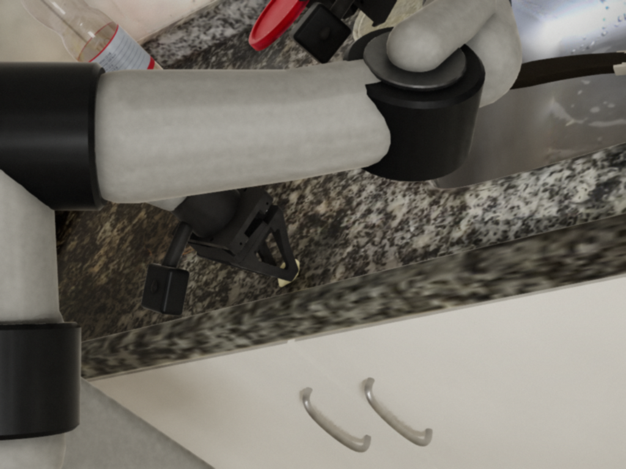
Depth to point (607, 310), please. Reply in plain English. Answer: About 0.833 metres.
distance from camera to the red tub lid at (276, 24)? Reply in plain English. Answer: I'd say 1.071 metres.
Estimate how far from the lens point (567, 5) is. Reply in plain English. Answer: 1.129 metres.
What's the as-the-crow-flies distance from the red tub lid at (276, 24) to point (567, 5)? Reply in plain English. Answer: Estimated: 0.333 metres.
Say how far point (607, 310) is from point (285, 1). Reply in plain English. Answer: approx 0.501 metres
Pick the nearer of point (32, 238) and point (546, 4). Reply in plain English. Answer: It looks like point (32, 238) is nearer.
